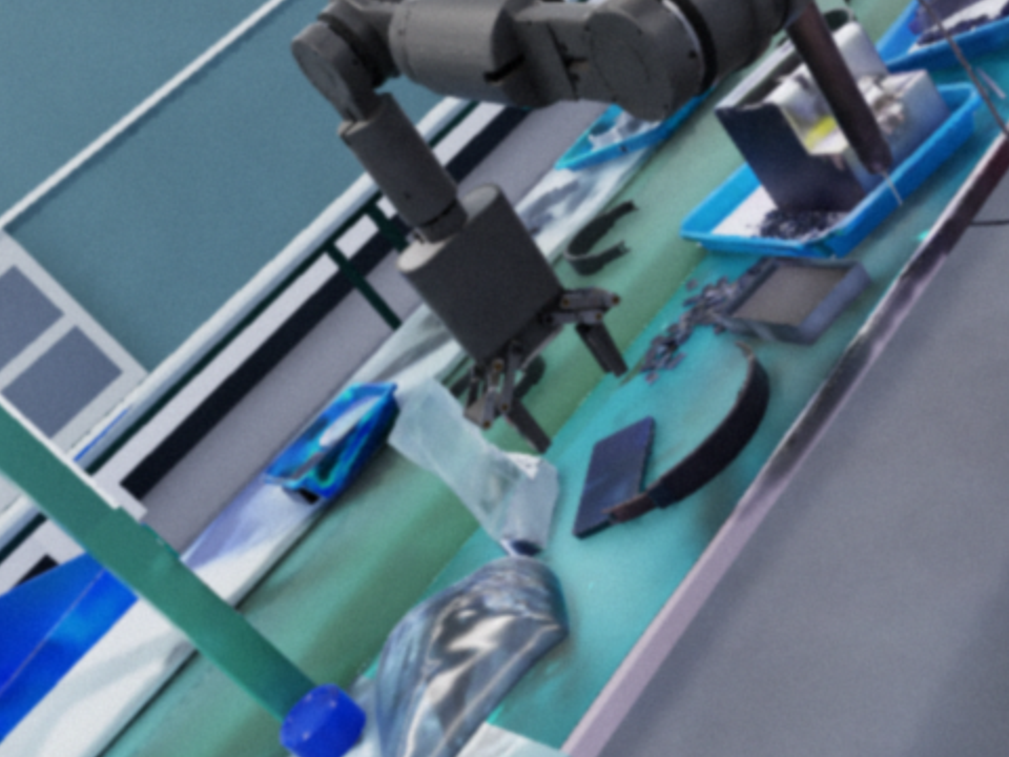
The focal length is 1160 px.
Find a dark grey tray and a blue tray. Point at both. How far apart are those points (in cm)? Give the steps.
Dark grey tray: at (789, 282), depth ≈ 124.3 cm
Blue tray: at (745, 209), depth ≈ 151.1 cm
Difference across the image ≈ 13.5 cm
Depth difference = 151.1 - 124.3 = 26.8 cm
Total distance = sqrt(difference across the image^2 + depth difference^2) = sqrt(13.5^2 + 26.8^2) = 30.0 cm
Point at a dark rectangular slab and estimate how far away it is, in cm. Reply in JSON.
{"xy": [616, 480], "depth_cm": 116.0}
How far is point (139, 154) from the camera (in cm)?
130.3
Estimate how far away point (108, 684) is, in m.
1.676
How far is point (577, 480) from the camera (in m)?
1.243
